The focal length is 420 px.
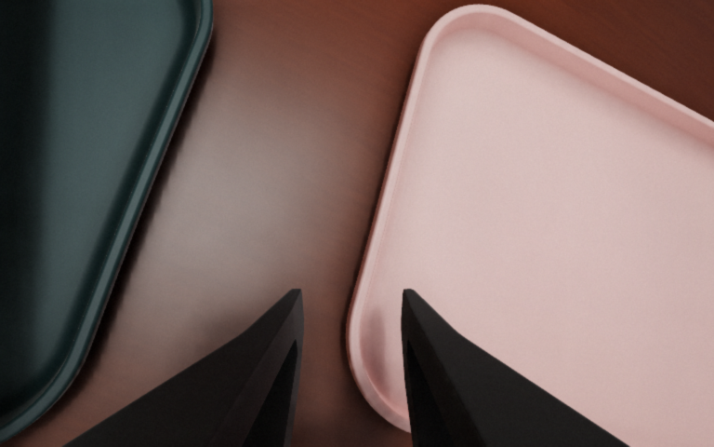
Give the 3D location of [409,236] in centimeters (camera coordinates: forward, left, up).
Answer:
(16.2, -2.0, -0.5)

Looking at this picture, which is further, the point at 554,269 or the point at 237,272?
the point at 554,269

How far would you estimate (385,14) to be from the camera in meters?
0.17

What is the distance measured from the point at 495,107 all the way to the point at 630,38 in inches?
3.92

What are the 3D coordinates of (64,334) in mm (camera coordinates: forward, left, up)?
(123, 86, -33)

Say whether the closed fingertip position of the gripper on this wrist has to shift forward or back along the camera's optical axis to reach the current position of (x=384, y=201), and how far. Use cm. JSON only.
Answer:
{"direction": "forward", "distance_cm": 2.3}

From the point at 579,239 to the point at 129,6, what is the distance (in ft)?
0.65

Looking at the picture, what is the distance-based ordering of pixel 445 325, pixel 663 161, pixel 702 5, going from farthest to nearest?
pixel 702 5 > pixel 663 161 > pixel 445 325

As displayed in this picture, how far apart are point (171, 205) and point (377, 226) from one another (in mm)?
69

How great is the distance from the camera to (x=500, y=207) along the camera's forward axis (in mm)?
176

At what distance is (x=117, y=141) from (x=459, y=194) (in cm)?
12.5

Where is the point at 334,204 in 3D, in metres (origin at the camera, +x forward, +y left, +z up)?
(0.157, 0.009, 0.007)

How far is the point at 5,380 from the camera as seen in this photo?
0.387 ft

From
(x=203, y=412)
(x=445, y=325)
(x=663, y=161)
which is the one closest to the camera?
(x=203, y=412)

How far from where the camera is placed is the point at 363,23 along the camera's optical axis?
0.561 feet

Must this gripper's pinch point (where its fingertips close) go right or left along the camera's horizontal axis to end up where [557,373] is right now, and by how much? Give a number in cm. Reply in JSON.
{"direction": "right", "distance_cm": 8.4}

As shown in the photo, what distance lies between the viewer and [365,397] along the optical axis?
5.33 inches

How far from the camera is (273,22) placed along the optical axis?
0.16 metres

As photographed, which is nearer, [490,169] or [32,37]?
[32,37]

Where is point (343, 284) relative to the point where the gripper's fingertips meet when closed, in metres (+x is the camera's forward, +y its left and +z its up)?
(0.030, 0.004, 0.002)

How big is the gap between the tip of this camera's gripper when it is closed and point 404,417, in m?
0.05

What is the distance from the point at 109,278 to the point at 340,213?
3.03 inches

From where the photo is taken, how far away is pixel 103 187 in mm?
132

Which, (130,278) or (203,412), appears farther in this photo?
(130,278)

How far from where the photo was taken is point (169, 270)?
0.449 feet

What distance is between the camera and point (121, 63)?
139 mm

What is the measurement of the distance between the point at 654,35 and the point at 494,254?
0.16 meters
